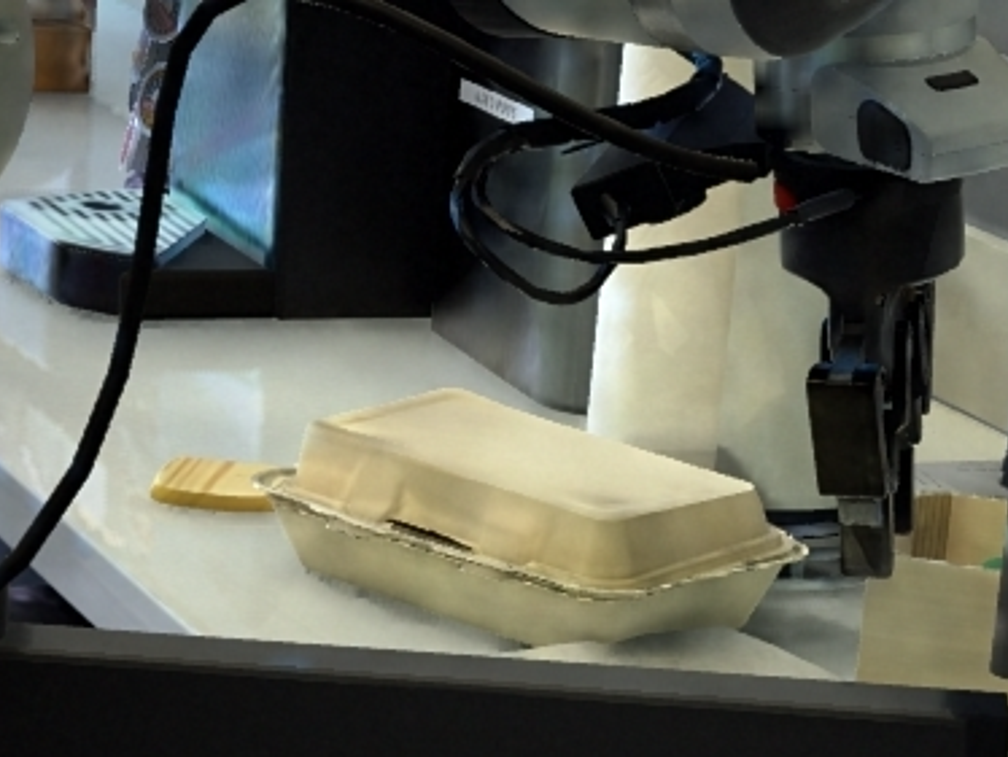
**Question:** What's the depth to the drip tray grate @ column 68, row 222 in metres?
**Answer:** About 2.31 m.

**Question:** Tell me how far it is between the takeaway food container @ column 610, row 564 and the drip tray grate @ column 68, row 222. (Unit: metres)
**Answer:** They're about 0.78 m apart.

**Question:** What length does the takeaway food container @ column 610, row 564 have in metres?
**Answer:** 0.22 m end to end.

